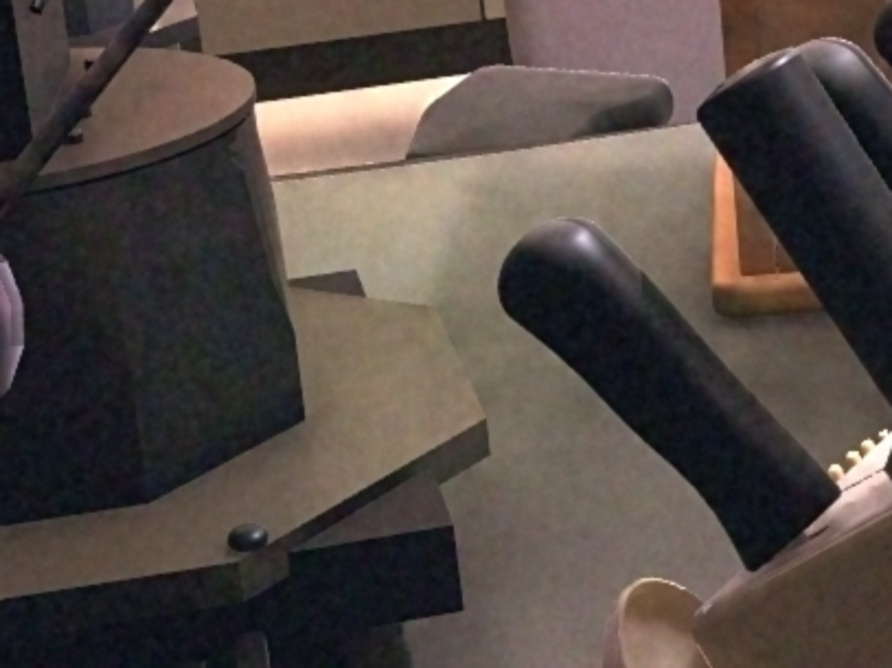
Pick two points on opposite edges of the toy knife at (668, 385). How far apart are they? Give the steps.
True size ≈ 1.5 cm
Opposite edges: (627, 424), (710, 347)
Size in pixels = √((710 - 627)² + (424 - 347)²) = 113 px
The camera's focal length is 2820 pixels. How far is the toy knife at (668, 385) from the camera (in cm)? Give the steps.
Depth = focal length · true size / size in pixels = 2820 · 1.5 / 113 = 37.4 cm
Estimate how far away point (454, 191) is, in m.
0.94
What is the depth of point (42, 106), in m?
0.61
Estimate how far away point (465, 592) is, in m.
0.64
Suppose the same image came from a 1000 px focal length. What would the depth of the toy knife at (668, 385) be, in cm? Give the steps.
Depth = focal length · true size / size in pixels = 1000 · 1.5 / 113 = 13.3 cm
